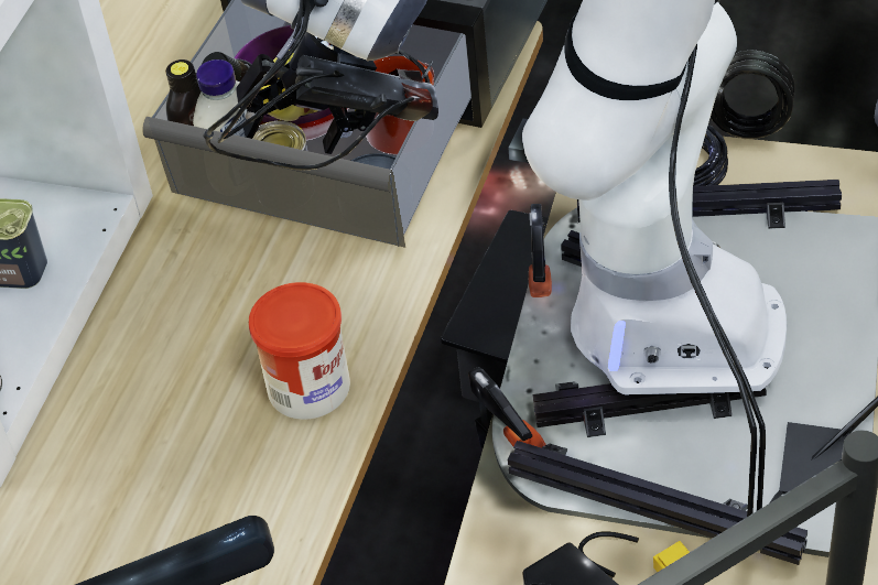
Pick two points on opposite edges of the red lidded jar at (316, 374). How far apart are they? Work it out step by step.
Real size: about 8.3 cm
Edges: (266, 386), (347, 368)
Size in the image = sqrt((347 - 266)^2 + (386 - 368)^2) = 83 px
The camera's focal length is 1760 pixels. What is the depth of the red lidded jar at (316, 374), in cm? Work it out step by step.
Depth = focal length * real size / size in the image = 1760 * 8.3 / 83 = 176.0 cm
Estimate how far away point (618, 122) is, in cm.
152.7
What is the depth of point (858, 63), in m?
3.39
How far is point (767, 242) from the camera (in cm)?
196.8
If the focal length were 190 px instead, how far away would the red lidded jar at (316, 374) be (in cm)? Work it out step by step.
Depth = focal length * real size / size in the image = 190 * 8.3 / 83 = 19.0 cm
